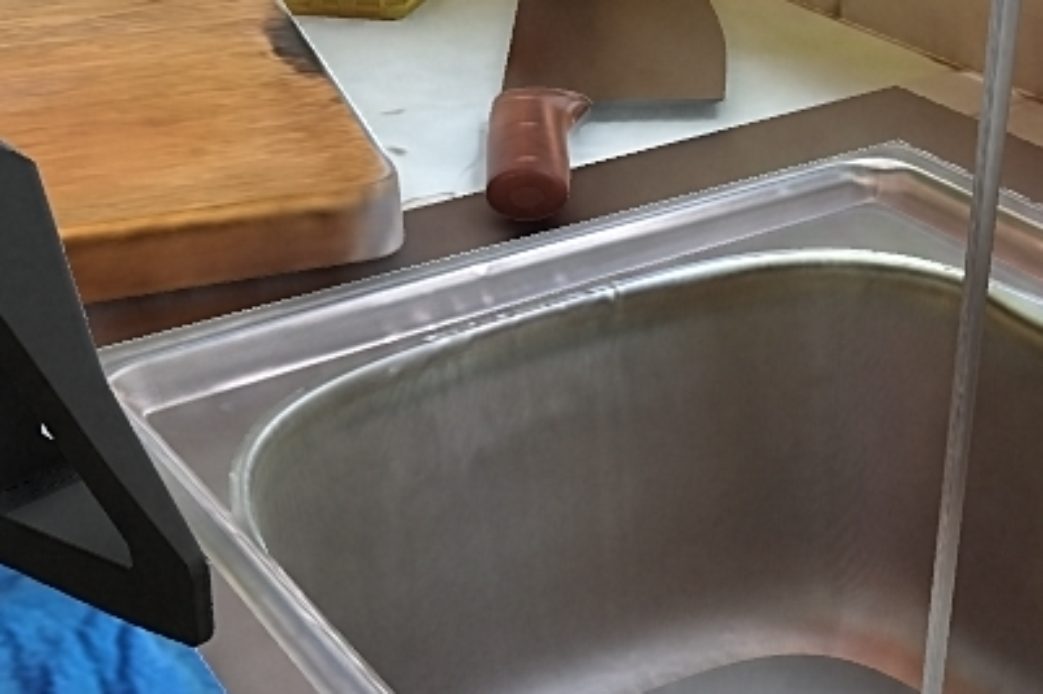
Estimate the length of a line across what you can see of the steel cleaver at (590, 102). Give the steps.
Actual size ~ 9.4 cm
Endpoints: (492, 102), (717, 102)
Apparent size = 717 - 492 = 225 px
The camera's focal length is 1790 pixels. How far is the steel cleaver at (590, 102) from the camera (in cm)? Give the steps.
Distance = focal length * actual size / apparent size = 1790 * 9.4 / 225 = 74.8 cm
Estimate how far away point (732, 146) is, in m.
0.729
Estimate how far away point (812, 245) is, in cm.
68.6
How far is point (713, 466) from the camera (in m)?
0.713
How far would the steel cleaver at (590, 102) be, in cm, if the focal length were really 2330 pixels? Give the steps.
Distance = focal length * actual size / apparent size = 2330 * 9.4 / 225 = 97.3 cm
